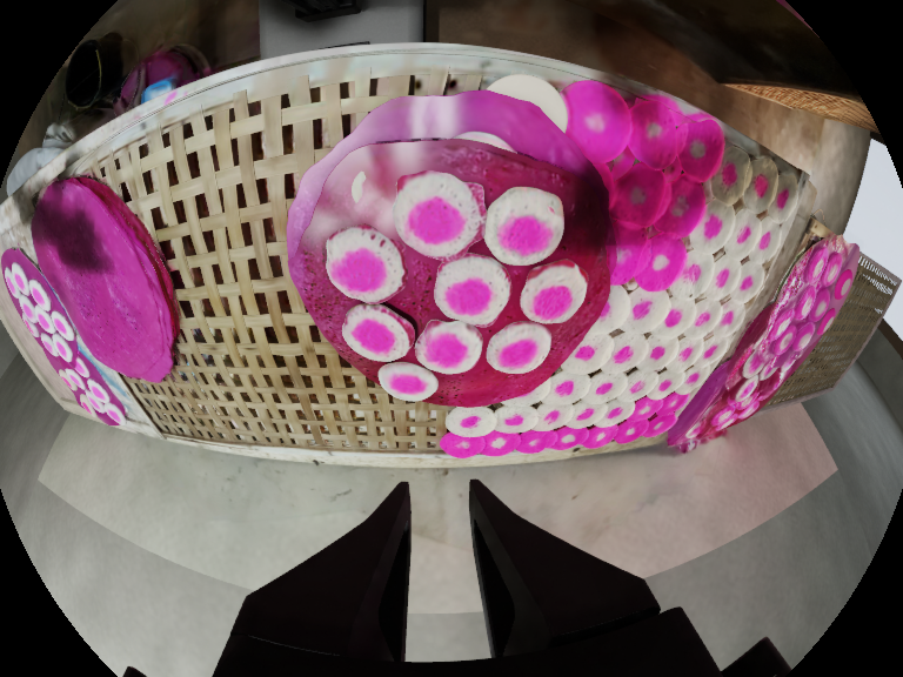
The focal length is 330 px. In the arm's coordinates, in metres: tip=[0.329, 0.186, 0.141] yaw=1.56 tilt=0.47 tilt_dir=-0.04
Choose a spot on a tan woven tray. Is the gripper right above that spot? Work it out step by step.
Tan woven tray: at (276, 79)
Going straight down, the gripper lands at: (436, 231)
Offset right in the image ≈ -0.145 m
Offset up in the image ≈ 0.151 m
Image right, in the arm's axes = (cos(yaw), sin(yaw)) = (cos(1.56), sin(1.56)) = (0.011, 1.000)
Image up, in the arm's axes = (-sin(yaw), cos(yaw)) = (-1.000, 0.011)
Move = offset right × image right + offset up × image up = -0.145 × (0.011, 1.000) + 0.151 × (-1.000, 0.011) = (-0.153, -0.143) m
Goal = tip + move = (0.329, 0.186) + (-0.153, -0.143) = (0.176, 0.043) m
Distance to move = √((-0.153)² + (-0.143)²) = 0.209 m
Lined up (within 0.02 m)? 0.209 ≥ 0.02, so no
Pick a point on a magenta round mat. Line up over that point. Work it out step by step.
Magenta round mat: at (398, 112)
Going straight down, the gripper lands at: (436, 231)
Offset right in the image ≈ -0.035 m
Offset up in the image ≈ 0.104 m
Image right, in the arm's axes = (cos(yaw), sin(yaw)) = (cos(1.56), sin(1.56)) = (0.011, 1.000)
Image up, in the arm's axes = (-sin(yaw), cos(yaw)) = (-1.000, 0.011)
Move = offset right × image right + offset up × image up = -0.035 × (0.011, 1.000) + 0.104 × (-1.000, 0.011) = (-0.104, -0.034) m
Goal = tip + move = (0.329, 0.186) + (-0.104, -0.034) = (0.225, 0.152) m
Distance to move = √((-0.104)² + (-0.034)²) = 0.109 m
Lined up already (within 0.02 m)? 0.109 ≥ 0.02, so no
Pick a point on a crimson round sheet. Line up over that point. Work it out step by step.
Crimson round sheet: at (495, 386)
Going straight down, the gripper lands at: (436, 231)
Offset right in the image ≈ 0.081 m
Offset up in the image ≈ -0.232 m
Image right, in the arm's axes = (cos(yaw), sin(yaw)) = (cos(1.56), sin(1.56)) = (0.011, 1.000)
Image up, in the arm's axes = (-sin(yaw), cos(yaw)) = (-1.000, 0.011)
Move = offset right × image right + offset up × image up = 0.081 × (0.011, 1.000) + (-0.232) × (-1.000, 0.011) = (0.233, 0.078) m
Goal = tip + move = (0.329, 0.186) + (0.233, 0.078) = (0.562, 0.264) m
Distance to move = √(0.233² + 0.078²) = 0.246 m
Lined up already (within 0.02 m)? 0.246 ≥ 0.02, so no
